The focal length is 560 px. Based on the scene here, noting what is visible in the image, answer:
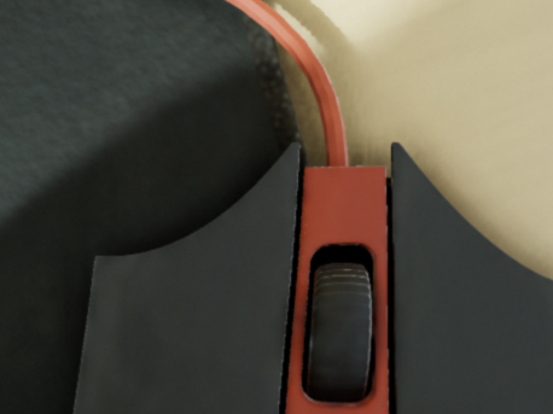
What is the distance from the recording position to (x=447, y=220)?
7.4 cm

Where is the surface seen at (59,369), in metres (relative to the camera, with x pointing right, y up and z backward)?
(-0.035, -0.027, -0.093)

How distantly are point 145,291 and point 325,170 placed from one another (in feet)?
0.095

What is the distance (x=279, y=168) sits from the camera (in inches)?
3.07

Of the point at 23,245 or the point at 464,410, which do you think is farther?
the point at 23,245

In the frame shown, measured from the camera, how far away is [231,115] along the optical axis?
0.095 meters

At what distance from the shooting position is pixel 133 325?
0.071 meters

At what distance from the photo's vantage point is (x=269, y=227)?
74mm

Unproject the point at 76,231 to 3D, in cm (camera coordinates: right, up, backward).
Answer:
(-3.3, -0.4, -9.5)

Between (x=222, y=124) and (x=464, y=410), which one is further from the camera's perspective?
(x=222, y=124)

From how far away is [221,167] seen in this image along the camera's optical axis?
9.4cm

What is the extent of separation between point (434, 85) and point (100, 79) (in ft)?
0.184

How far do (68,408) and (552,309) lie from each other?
0.077 meters

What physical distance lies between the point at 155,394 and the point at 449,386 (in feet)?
0.114

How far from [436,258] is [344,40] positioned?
4.5 centimetres

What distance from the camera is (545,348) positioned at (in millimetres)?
68

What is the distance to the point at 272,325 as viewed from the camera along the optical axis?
67 mm

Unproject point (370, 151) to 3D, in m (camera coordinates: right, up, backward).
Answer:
(0.016, 0.009, -0.095)

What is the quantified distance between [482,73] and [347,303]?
5.3cm

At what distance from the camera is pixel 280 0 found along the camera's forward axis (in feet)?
0.327
